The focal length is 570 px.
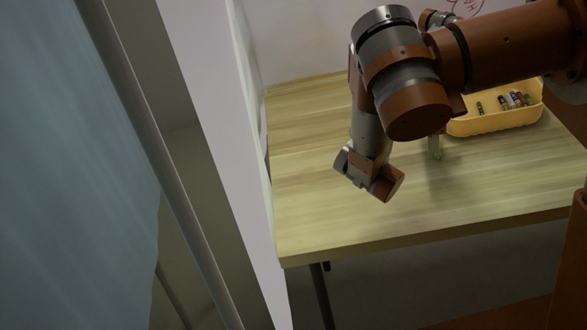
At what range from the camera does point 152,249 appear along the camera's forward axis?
1396 millimetres

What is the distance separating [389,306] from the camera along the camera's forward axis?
188.1 cm

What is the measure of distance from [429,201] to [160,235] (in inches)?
55.07

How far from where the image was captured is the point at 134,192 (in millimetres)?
1374

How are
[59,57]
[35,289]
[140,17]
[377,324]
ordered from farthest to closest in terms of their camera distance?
[140,17] → [377,324] → [59,57] → [35,289]

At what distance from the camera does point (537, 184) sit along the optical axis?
1.178 meters

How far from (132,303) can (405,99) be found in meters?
0.849

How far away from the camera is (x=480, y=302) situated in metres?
1.832

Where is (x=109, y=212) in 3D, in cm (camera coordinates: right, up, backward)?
(-38.1, -9.9, -118.3)

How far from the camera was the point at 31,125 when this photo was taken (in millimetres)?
926

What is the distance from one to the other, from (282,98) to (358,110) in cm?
81.7

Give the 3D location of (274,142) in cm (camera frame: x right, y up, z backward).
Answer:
(-4.8, 5.5, -143.2)

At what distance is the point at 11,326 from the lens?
0.780 metres

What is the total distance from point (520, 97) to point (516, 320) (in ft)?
1.875

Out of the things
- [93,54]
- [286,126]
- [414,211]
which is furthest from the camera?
[286,126]

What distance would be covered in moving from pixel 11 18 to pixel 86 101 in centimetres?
26.5

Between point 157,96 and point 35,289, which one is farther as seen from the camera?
point 157,96

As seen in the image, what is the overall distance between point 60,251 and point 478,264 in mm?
1430

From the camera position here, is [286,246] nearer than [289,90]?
Yes

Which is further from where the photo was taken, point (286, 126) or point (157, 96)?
point (157, 96)

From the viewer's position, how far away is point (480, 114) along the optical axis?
1362 mm

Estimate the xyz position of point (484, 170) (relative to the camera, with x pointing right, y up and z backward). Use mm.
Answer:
(411, -12, -1234)

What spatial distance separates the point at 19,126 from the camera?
88.4 centimetres
